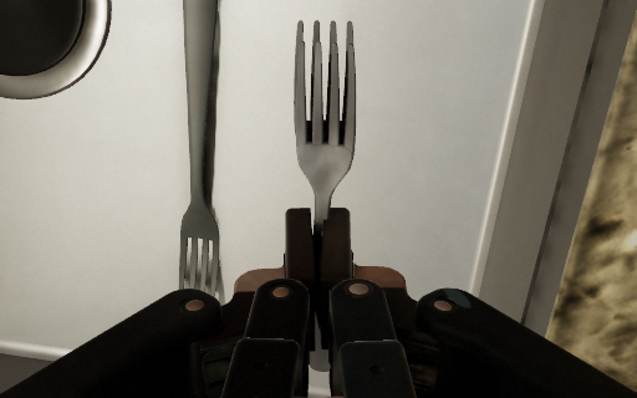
The table fork at [204, 20] is at a depth of fourteen inches.
The camera is separated from the point at [392, 64] by fourteen inches.
The 3D distance between the point at [392, 64] and the table fork at [204, 20] comes to four inches.
From the viewpoint of this photo, the point at [34, 105] is sixteen inches away.
The camera sees the point at [533, 56] at a depth of fourteen inches.
A straight line from the point at [615, 264] to the point at [34, 105] would be twelve inches long.
Between the point at [615, 260] and the point at [398, 167], the one lying at greater depth is the point at [398, 167].
